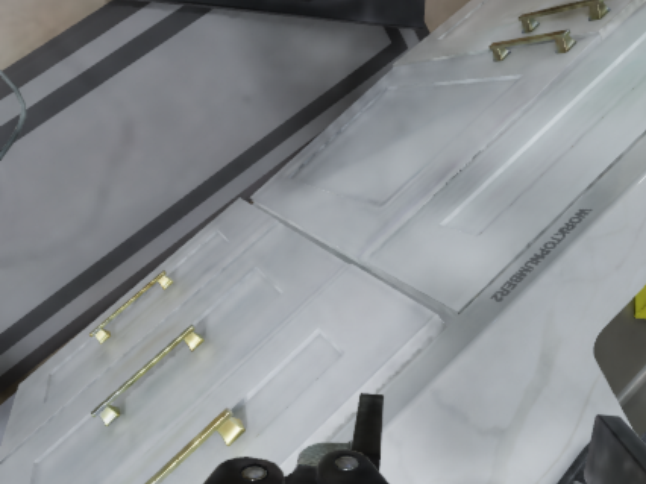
The surface at [323, 331]: nearer than 80 cm to the end effector's fingertips?
Yes.
how much left or right till im lined up with the surface at [516, 345]
Right 6.4 cm.
How far forward is the surface at [516, 345], measured from the fingertips along where the gripper points?
About 22.9 cm.
